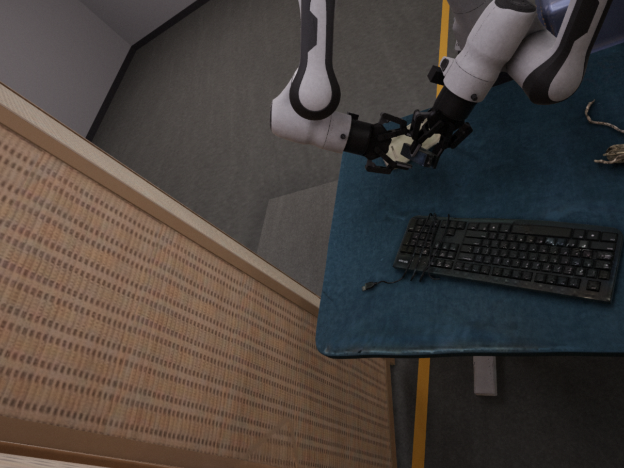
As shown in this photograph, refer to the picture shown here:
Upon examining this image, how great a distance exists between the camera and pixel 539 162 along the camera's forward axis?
40.15 inches

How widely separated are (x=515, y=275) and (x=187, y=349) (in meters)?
0.694

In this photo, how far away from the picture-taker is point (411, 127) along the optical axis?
3.164ft

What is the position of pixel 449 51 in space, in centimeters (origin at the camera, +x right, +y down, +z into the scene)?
(76.6, -101.3, 250.9)

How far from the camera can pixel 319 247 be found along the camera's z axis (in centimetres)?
238.6

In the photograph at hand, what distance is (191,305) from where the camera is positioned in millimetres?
1010

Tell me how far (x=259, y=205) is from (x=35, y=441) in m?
2.263

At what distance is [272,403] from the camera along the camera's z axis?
1.142 meters

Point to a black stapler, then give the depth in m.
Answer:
(425, 156), 0.978 m

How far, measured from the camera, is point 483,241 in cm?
98.7

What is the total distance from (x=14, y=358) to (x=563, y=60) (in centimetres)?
99.6

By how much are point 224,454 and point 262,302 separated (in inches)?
15.29

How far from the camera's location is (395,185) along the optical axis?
124.1cm

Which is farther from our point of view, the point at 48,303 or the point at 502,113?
the point at 502,113

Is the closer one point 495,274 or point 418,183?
point 495,274

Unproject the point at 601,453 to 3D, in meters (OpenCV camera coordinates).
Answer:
(0.841, 0.638, 1.319)

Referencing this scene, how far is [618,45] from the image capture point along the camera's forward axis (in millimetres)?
1041

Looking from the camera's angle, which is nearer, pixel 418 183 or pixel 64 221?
pixel 64 221

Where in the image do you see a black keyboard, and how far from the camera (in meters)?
[454, 242], 1.030 meters
